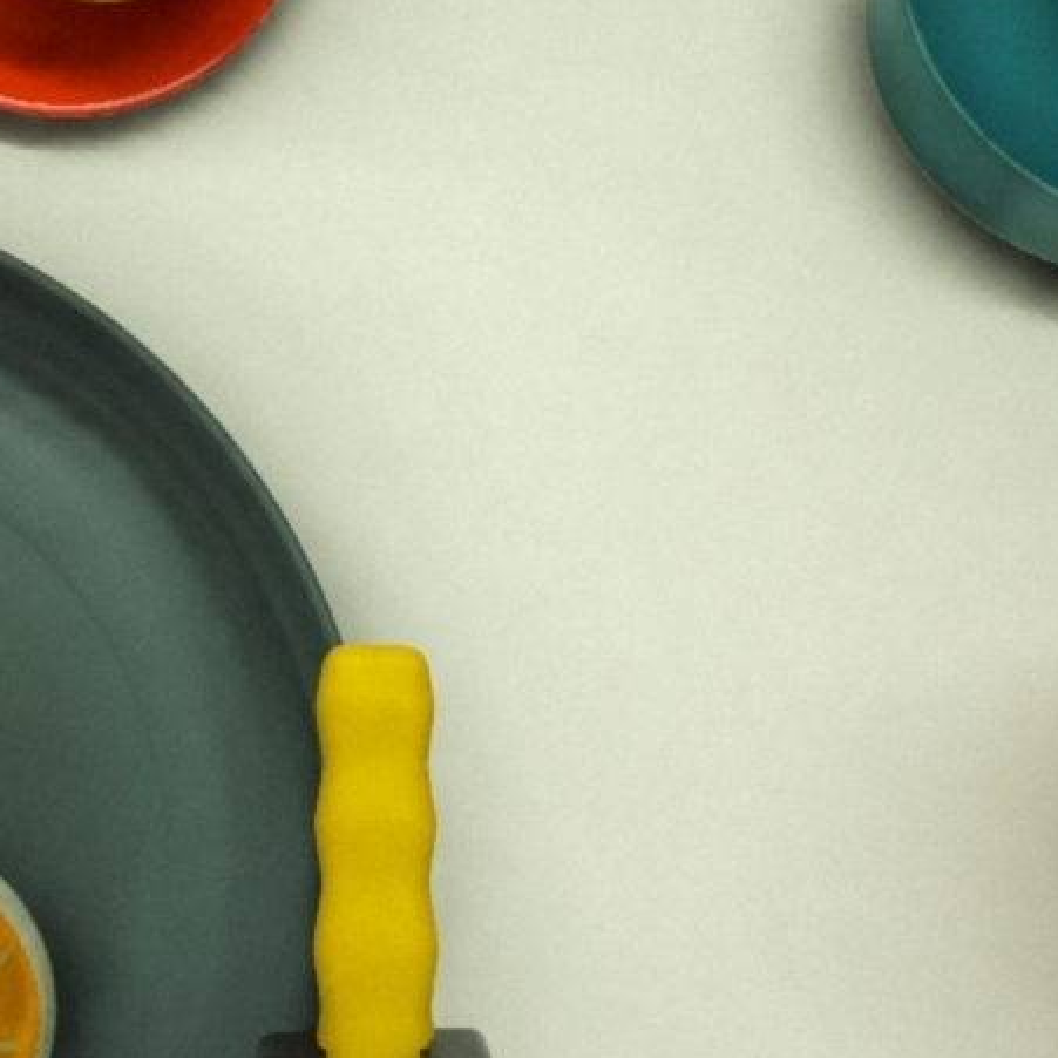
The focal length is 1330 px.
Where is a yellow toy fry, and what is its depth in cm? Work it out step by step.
Pixel: (371, 815)
Opposite edges: (317, 924), (435, 924)
Size in pixels = 435 - 317 = 118 px
Actual size ~ 1.2 cm
Distance from the camera = focal length * actual size / size in pixels = 1330 * 1.2 / 118 = 13.5 cm
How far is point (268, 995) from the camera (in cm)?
23.5
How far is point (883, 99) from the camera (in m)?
0.282
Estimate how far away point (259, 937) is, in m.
0.238
